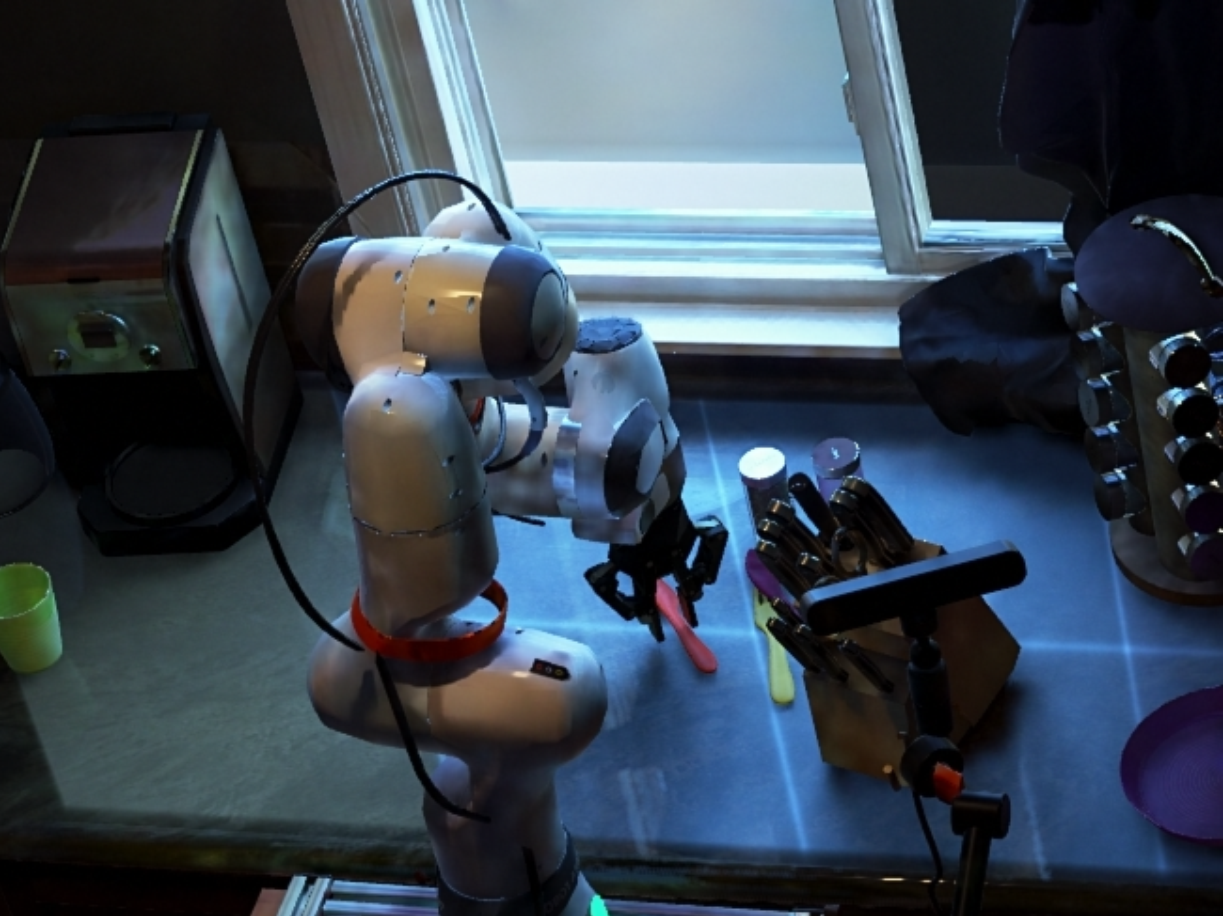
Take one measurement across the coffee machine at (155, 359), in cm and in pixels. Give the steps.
Physical size ≈ 43.5 cm
Endpoints: (81, 116), (214, 552)
Size in pixels = √((214 − 81)² + (552 − 116)²) = 456 px
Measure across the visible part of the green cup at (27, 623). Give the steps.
Physical size ≈ 10.5 cm
Endpoints: (0, 568), (49, 667)
Size in pixels = √((49 − 0)² + (667 − 568)²) = 110 px
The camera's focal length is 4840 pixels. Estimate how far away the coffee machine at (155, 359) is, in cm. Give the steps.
Depth = focal length × physical size ÷ size in pixels = 4840 × 43.5 ÷ 456 = 461.7 cm
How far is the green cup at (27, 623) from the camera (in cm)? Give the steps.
Depth = focal length × physical size ÷ size in pixels = 4840 × 10.5 ÷ 110 = 462.0 cm
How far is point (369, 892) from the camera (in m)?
4.28
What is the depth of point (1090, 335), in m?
4.23
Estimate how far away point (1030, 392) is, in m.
4.45
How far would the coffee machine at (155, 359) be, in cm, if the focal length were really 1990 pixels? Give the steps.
Depth = focal length × physical size ÷ size in pixels = 1990 × 43.5 ÷ 456 = 189.8 cm
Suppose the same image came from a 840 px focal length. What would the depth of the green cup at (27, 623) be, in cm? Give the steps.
Depth = focal length × physical size ÷ size in pixels = 840 × 10.5 ÷ 110 = 80.2 cm
